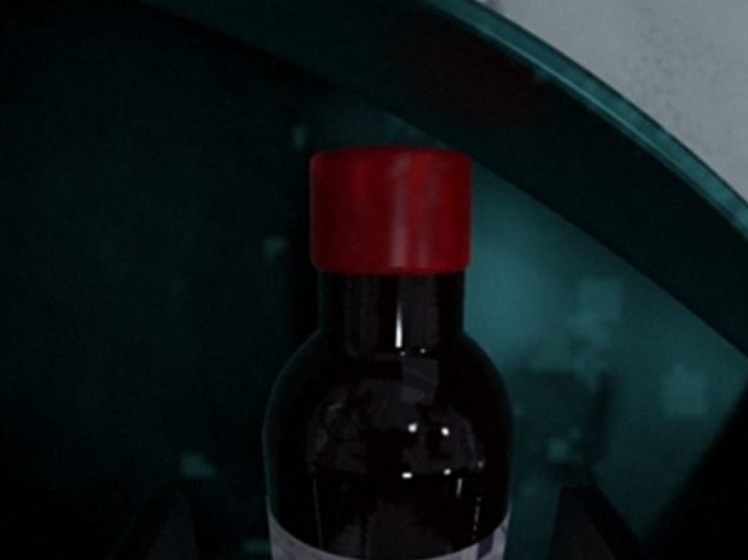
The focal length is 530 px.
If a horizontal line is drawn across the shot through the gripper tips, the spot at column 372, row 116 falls above it.
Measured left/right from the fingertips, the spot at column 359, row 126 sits 0.003m left.
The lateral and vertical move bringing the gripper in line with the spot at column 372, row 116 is 0.000m left and 0.078m up.
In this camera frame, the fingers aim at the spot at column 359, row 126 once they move up.
